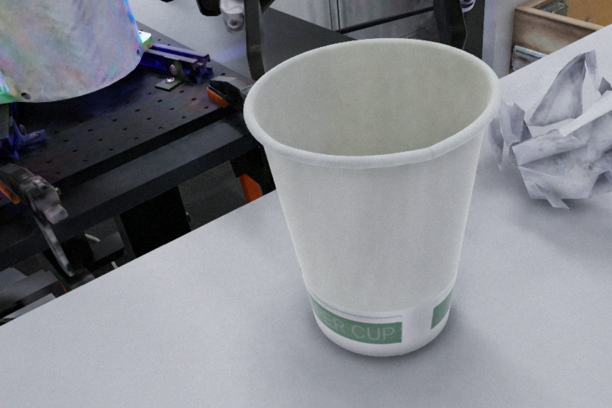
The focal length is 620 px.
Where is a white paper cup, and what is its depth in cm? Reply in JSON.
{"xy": [344, 124], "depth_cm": 26.4}
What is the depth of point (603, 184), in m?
0.30
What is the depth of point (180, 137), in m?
0.59
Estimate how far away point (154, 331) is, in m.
0.28
